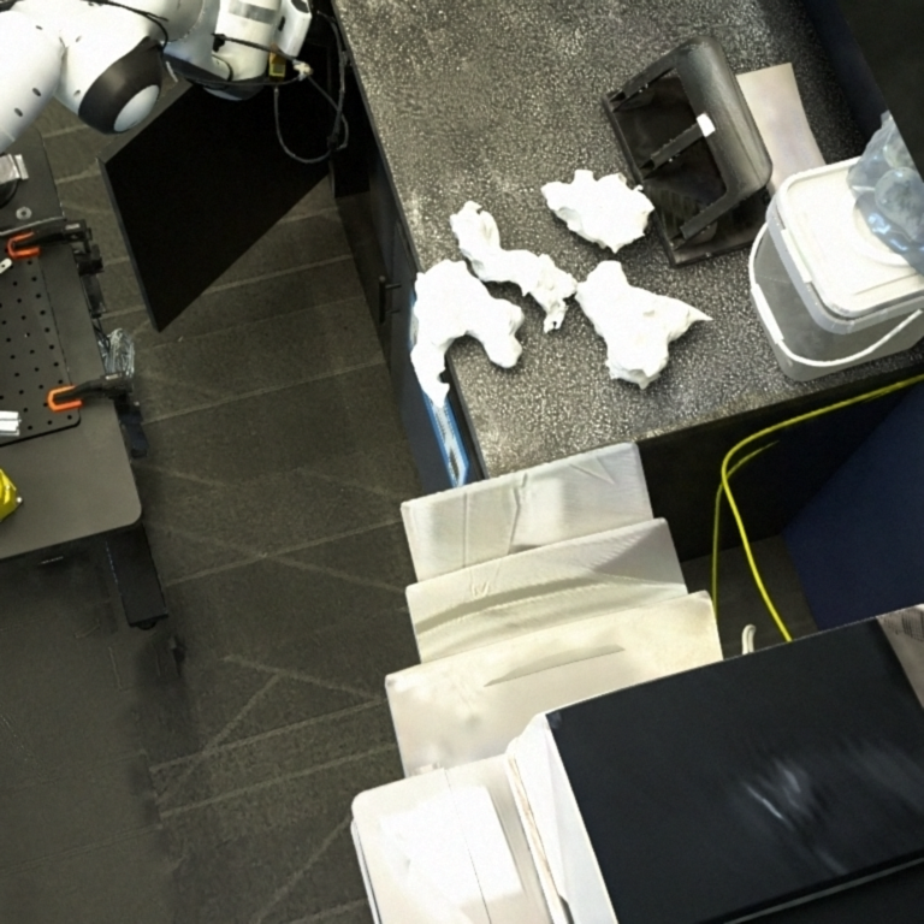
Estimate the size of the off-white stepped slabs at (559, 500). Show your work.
True span ≈ 29.6 cm
Opposite edges: (407, 542), (644, 478)
Span in the image = √((644 − 407)² + (542 − 478)²) = 245 px
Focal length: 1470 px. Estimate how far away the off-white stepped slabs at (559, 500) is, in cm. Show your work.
Depth = focal length × true span / span in the image = 1470 × 29.6 / 245 = 177.6 cm
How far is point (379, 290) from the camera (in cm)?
222.4
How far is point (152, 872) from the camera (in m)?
2.469
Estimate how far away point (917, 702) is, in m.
1.415
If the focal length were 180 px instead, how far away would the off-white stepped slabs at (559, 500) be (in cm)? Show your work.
Depth = focal length × true span / span in the image = 180 × 29.6 / 245 = 21.7 cm
